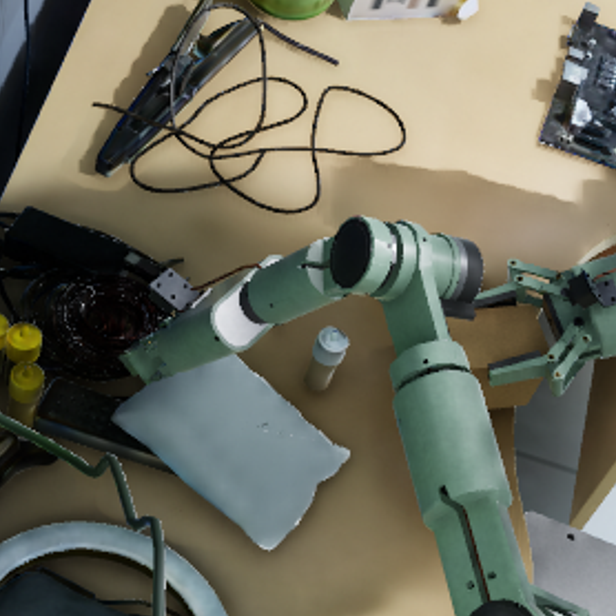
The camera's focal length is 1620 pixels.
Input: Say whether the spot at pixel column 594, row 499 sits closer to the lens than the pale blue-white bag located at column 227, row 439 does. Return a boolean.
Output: False
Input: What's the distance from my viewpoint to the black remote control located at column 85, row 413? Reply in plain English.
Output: About 1.46 m from the camera.
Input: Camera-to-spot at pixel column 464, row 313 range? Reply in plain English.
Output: Looks like 1.20 m.
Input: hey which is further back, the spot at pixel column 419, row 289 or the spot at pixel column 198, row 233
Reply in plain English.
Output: The spot at pixel column 198, row 233 sits farther back.
